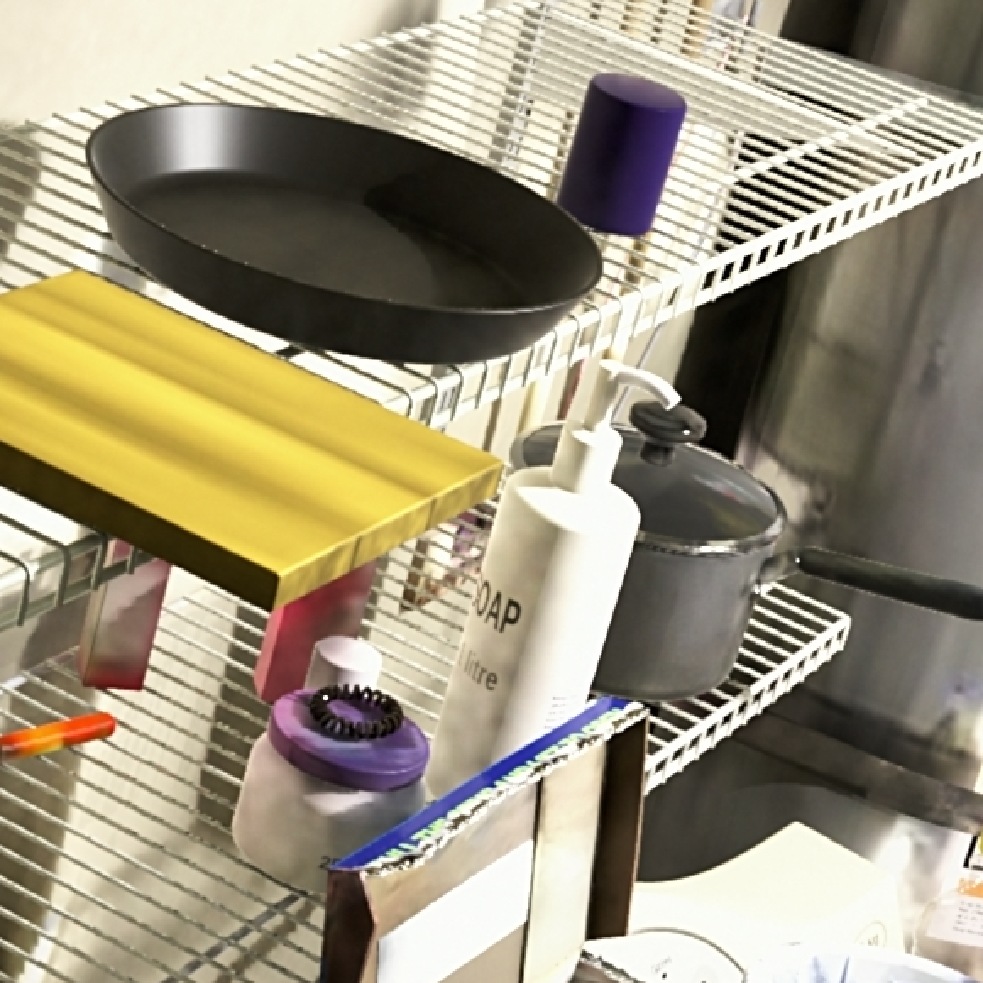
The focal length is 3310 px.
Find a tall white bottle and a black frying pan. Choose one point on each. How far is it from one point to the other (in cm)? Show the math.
Tall white bottle: pixel (554, 582), depth: about 189.2 cm
Black frying pan: pixel (391, 241), depth: about 169.8 cm
Difference across the image: about 20.1 cm
Depth difference = 189.2 - 169.8 = 19.4 cm
Distance = sqrt(difference across the image^2 + depth difference^2) = sqrt(20.1^2 + 19.4^2) = 27.9 cm
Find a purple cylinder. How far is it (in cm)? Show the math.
Position in the image: (637, 141)
Edges: (599, 231), (642, 78)
Apparent size = sqrt((642 - 599)^2 + (231 - 78)^2) = 159 px
Actual size: about 8.9 cm
Depth = focal length * actual size / apparent size = 3310 * 8.9 / 159 = 185.3 cm
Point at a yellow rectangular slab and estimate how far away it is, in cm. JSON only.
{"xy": [60, 417], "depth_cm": 135.0}
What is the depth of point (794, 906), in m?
2.484
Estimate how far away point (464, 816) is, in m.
1.707
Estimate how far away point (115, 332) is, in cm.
144.7
